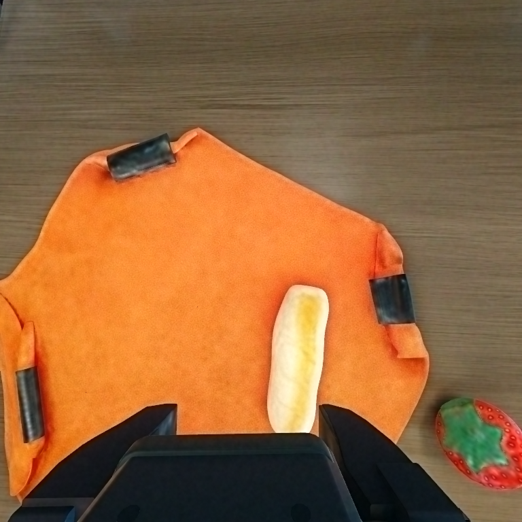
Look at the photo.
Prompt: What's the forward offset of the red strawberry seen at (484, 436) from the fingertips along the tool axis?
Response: approximately 4.0 cm

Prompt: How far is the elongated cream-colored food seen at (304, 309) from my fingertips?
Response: approximately 7.4 cm

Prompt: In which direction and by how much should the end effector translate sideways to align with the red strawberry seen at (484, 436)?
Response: right: 12.6 cm

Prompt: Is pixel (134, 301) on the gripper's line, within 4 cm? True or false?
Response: false

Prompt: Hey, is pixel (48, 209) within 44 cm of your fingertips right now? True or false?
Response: true

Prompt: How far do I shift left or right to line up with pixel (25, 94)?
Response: left: 19.5 cm

